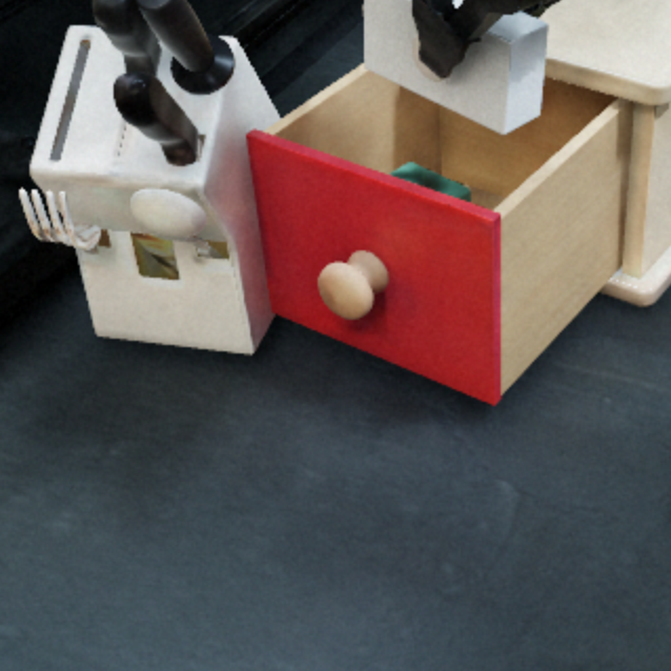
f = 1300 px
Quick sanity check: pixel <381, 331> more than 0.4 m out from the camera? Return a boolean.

true

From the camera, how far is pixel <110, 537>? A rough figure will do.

0.49 m

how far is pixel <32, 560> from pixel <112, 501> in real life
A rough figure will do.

0.04 m

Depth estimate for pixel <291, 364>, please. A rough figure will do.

0.56 m

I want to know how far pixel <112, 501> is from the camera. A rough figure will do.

0.51 m

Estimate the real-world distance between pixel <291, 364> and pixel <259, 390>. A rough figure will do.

0.02 m

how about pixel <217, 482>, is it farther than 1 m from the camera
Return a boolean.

false

